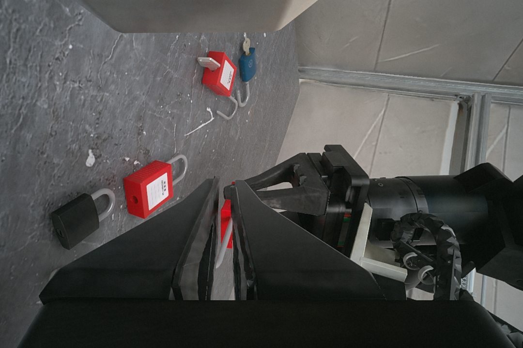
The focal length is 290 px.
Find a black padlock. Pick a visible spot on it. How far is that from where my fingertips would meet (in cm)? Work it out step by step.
Where the fingertips would meet: at (225, 192), depth ≈ 12.3 cm
Black padlock: at (82, 212), depth ≈ 21.2 cm
Forward = object depth − fingertip depth = 21.2 − 12.3 = 8.9 cm
Right of the fingertips ≈ -10.6 cm
Down from the fingertips ≈ 2.0 cm
Total distance = √(forward² + right² + down²) = √(8.9² + (-10.6)² + 2.0²) = 14.0 cm
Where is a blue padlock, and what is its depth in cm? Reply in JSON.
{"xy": [248, 64], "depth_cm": 42.0}
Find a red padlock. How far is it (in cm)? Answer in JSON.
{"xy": [218, 79], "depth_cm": 33.2}
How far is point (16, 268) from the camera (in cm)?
18.9
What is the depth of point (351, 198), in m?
0.215
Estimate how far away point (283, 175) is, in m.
0.253
